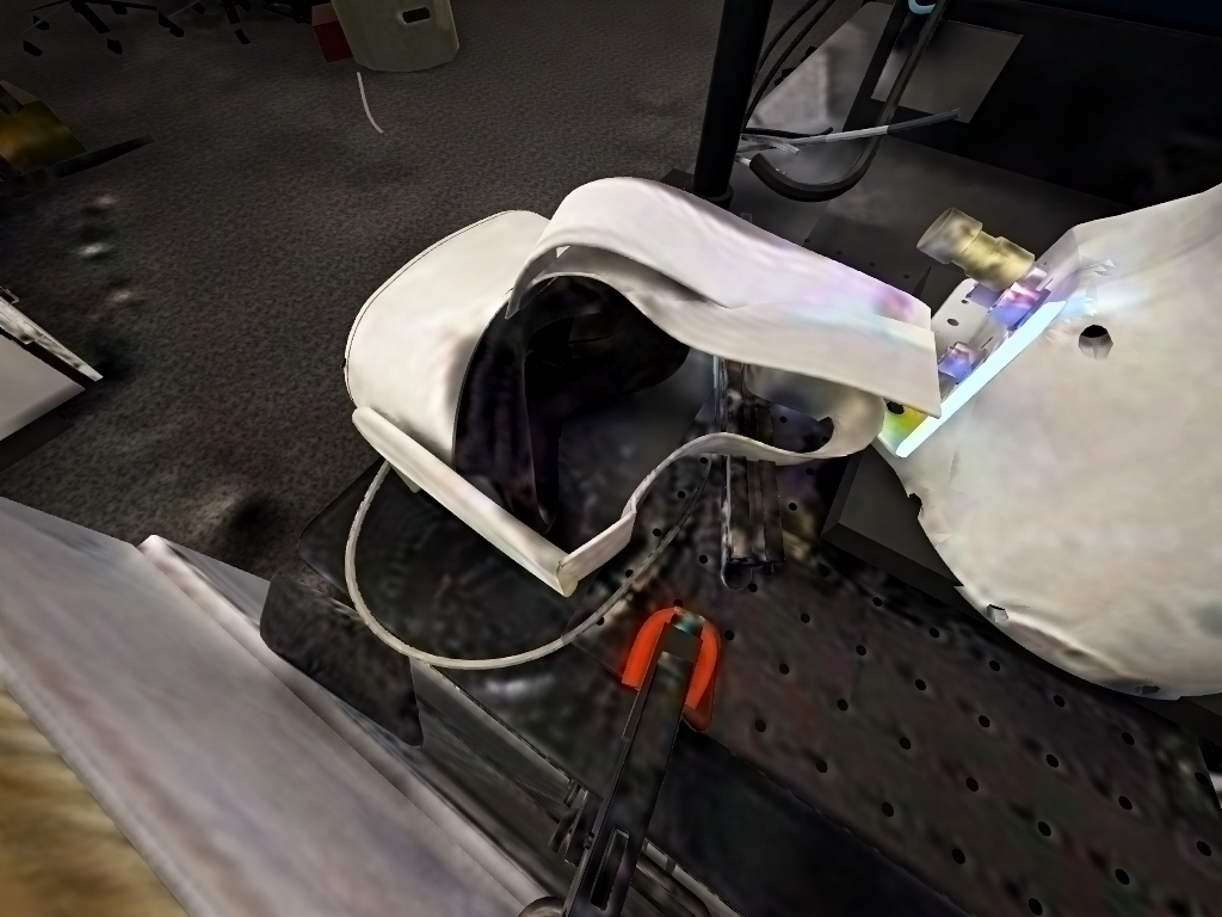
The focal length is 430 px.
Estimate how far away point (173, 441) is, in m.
1.102
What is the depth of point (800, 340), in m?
0.139
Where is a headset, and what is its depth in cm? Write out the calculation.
Position in the image: (460, 363)
Edge pixels: (397, 469), (833, 260)
Apparent size = √((833 − 397)² + (469 − 260)²) = 484 px
Actual size ≈ 18.2 cm
Distance = focal length × actual size ÷ apparent size = 430 × 18.2 ÷ 484 = 16.2 cm
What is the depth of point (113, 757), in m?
0.128
